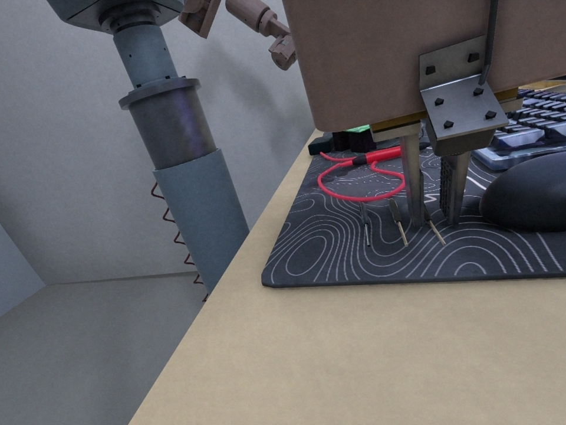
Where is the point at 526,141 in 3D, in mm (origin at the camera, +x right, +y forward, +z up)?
(235, 275, 69)

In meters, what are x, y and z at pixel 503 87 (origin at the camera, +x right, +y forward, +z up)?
(0.113, 0.145, 0.065)

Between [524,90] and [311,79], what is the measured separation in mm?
489

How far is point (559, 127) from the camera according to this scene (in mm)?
267

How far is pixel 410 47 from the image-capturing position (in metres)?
0.138

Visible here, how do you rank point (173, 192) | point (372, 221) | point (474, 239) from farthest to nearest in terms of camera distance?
point (173, 192) → point (372, 221) → point (474, 239)

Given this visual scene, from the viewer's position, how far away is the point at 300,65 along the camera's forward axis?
160 mm

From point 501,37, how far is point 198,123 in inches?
21.23

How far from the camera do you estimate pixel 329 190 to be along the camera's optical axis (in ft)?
1.139

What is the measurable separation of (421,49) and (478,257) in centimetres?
13.2

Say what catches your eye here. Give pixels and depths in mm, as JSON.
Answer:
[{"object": "red probe", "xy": [359, 160], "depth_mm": 415}]

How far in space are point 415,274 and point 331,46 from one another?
0.147 metres

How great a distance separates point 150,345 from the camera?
3.971ft

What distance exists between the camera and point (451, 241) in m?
0.202

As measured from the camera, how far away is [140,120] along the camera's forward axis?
0.531 meters

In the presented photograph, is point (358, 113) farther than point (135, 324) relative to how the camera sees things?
No

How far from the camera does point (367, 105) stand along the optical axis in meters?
0.157

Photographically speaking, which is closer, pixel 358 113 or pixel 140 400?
pixel 358 113
